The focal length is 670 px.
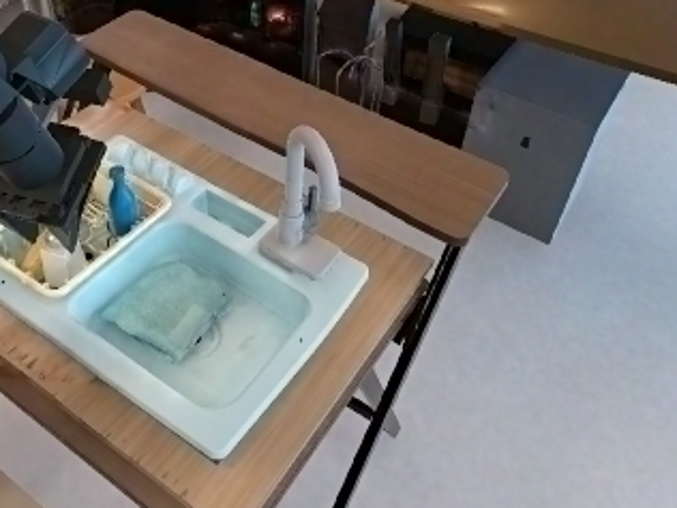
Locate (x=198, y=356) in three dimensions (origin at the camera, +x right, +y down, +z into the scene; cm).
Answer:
(-15.0, 10.6, 72.7)

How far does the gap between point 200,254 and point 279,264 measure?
0.112 m

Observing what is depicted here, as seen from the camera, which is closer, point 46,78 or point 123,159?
point 46,78

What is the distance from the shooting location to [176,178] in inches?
31.14

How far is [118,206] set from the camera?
73.7 centimetres

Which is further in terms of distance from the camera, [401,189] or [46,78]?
[401,189]

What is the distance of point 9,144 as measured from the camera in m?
0.551

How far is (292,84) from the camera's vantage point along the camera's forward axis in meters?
0.945

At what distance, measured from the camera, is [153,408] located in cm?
62.0

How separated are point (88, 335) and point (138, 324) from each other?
2.95 inches

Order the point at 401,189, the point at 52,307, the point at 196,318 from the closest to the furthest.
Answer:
the point at 52,307 < the point at 196,318 < the point at 401,189

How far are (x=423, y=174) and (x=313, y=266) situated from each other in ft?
0.669

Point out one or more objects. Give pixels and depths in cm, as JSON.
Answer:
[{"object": "faucet spout", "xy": [288, 234], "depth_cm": 73.4}, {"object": "teal cloth", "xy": [176, 305], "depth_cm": 75.3}, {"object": "yellow dish rack", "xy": [146, 198], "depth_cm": 79.7}, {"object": "toy sink basin", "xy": [196, 223], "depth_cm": 76.9}]

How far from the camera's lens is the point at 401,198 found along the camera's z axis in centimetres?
80.6

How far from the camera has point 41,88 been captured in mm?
561

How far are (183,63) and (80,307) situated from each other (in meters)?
0.425

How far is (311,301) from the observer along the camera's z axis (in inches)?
28.02

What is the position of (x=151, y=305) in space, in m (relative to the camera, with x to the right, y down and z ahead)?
(-0.208, 0.054, 0.749)
